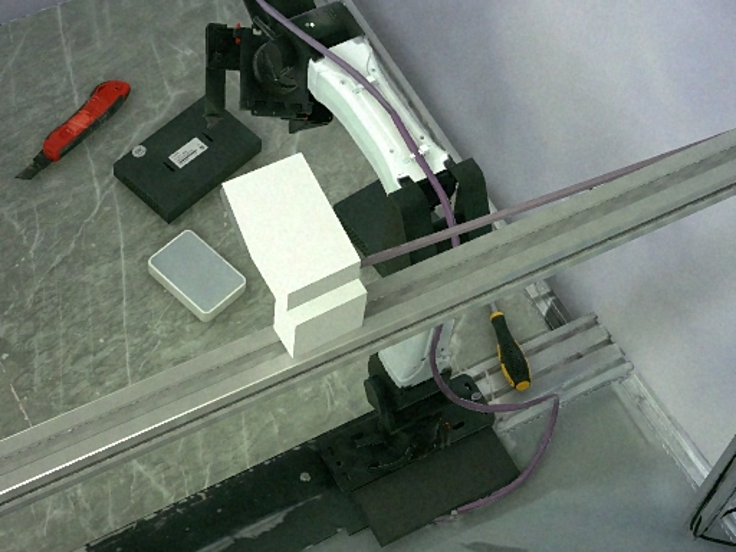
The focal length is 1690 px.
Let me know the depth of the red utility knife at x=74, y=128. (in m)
2.11 m

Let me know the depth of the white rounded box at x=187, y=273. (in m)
2.01 m

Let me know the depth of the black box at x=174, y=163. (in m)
2.09 m

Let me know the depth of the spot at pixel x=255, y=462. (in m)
1.92 m

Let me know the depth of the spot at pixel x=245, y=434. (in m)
1.94 m

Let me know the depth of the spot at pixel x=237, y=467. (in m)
1.92 m

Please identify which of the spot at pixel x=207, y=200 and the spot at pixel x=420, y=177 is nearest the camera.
the spot at pixel x=420, y=177

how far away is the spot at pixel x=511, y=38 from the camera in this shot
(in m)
1.97 m

